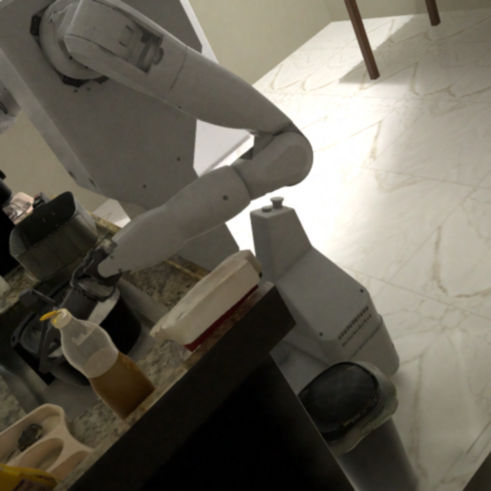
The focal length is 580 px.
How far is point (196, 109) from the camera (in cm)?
110.4
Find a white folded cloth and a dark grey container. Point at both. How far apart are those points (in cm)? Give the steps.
White folded cloth: at (198, 300), depth ≈ 85.4 cm
Dark grey container: at (55, 225), depth ≈ 158.0 cm
Gap across the image ≈ 46.9 cm
Depth gap = 158.0 - 85.4 = 72.6 cm
Distance = √(gap across the image² + depth gap²) = √(46.9² + 72.6²) = 86.4 cm
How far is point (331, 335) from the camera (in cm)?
160.0
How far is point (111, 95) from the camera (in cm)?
121.2
